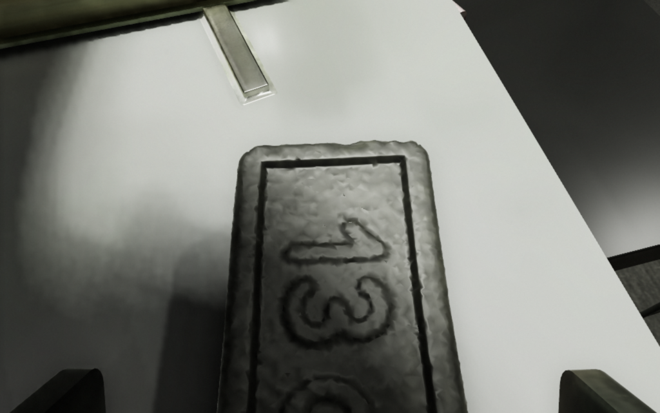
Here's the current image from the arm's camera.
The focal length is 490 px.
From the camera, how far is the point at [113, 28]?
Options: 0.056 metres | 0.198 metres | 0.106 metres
0.198 metres
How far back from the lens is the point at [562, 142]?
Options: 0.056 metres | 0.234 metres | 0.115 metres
0.234 metres
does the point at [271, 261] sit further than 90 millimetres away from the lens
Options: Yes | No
Yes
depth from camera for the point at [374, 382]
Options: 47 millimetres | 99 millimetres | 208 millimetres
99 millimetres
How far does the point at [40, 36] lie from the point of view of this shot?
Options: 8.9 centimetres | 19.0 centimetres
19.0 centimetres
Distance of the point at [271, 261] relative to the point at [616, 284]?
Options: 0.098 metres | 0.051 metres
0.098 metres
